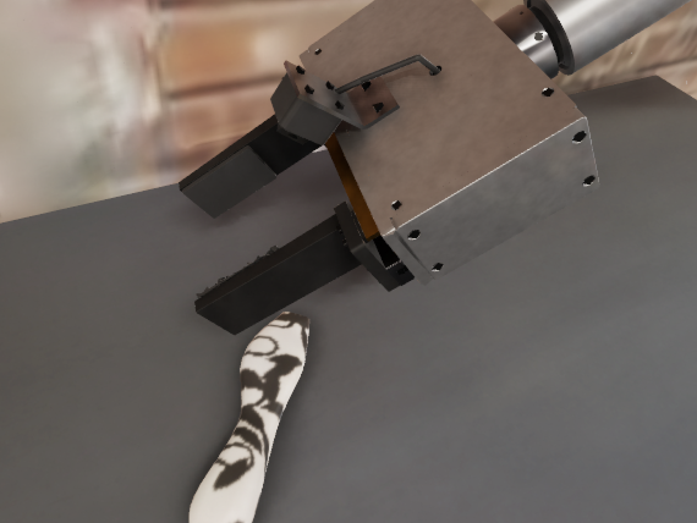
more distant: point 675,117 or point 687,431:
point 675,117
depth difference (point 71,485 farther than point 457,132) (metres):
0.040
camera range to point 118,215 (metres):
0.369
